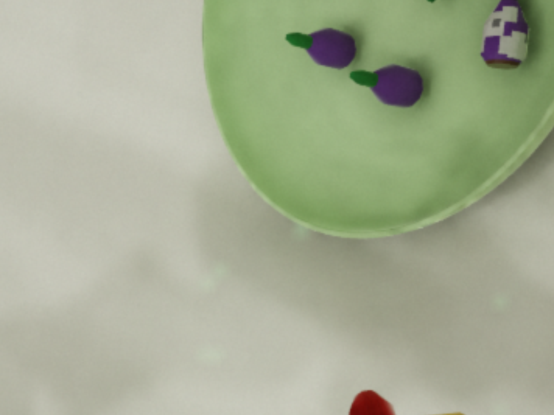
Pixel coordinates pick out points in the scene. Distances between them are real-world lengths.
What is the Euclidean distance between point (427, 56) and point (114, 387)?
around 0.246 m
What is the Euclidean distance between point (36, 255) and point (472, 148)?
around 0.306 m
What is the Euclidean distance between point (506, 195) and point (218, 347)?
around 0.166 m
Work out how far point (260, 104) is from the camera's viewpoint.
around 0.479 m
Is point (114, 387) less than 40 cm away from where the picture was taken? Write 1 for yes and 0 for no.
0
